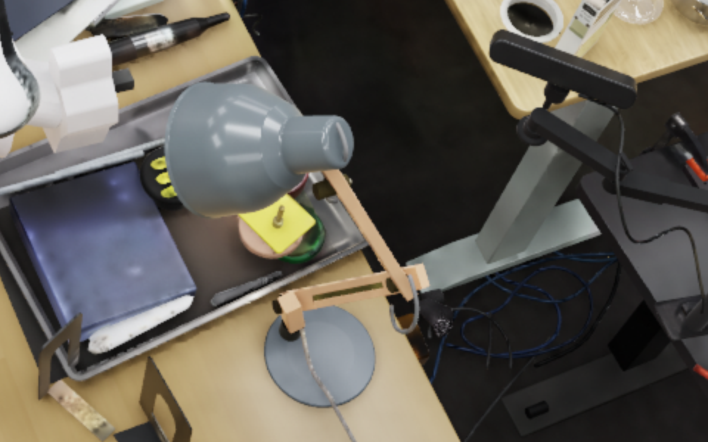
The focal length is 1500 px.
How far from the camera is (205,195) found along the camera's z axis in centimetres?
154.3

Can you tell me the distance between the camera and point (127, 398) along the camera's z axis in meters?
1.86

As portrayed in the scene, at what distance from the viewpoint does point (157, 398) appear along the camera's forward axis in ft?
6.14

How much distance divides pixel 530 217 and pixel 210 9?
0.78 m

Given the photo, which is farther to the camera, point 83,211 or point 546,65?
point 83,211

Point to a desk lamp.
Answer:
(213, 123)

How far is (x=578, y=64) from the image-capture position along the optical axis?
1.70 metres

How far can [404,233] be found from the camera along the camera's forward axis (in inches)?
111.10

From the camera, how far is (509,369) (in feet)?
8.89

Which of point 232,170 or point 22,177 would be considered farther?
point 22,177

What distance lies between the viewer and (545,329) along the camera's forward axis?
9.135ft

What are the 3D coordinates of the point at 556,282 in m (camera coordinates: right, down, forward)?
(0.382, 0.115, 2.837)

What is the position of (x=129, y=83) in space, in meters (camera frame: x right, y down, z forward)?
(-0.268, -0.164, 1.772)

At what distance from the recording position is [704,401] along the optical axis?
9.116ft

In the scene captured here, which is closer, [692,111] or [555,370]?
[555,370]

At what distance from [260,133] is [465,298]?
4.312ft

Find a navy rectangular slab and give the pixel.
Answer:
(96, 255)

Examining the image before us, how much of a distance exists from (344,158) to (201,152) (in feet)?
0.48

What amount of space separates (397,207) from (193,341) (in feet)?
3.24
